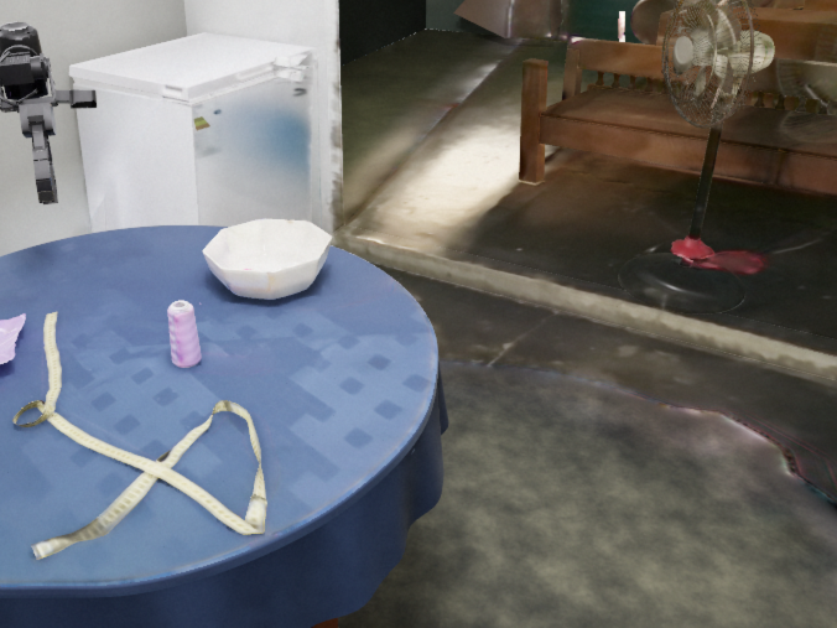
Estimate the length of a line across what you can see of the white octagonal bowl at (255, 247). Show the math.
Real size ≈ 21.9 cm
Opposite edges: (204, 255), (324, 262)
Apparent size = √((324 - 204)² + (262 - 255)²) = 120 px
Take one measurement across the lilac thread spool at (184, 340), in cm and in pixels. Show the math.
Real size ≈ 11.0 cm
Opposite edges: (178, 300), (188, 367)
Apparent size = √((188 - 178)² + (367 - 300)²) = 68 px
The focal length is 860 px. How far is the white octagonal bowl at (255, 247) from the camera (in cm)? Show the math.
Depth = focal length × real size / apparent size = 860 × 21.9 / 120 = 156.9 cm
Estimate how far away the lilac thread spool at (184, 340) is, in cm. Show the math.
Depth = focal length × real size / apparent size = 860 × 11.0 / 68 = 139.1 cm
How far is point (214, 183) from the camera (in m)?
2.77
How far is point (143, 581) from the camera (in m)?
1.00
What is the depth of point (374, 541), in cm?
117.6
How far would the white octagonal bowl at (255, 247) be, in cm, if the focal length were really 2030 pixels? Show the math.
Depth = focal length × real size / apparent size = 2030 × 21.9 / 120 = 370.5 cm
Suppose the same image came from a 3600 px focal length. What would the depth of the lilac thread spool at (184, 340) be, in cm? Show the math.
Depth = focal length × real size / apparent size = 3600 × 11.0 / 68 = 582.4 cm
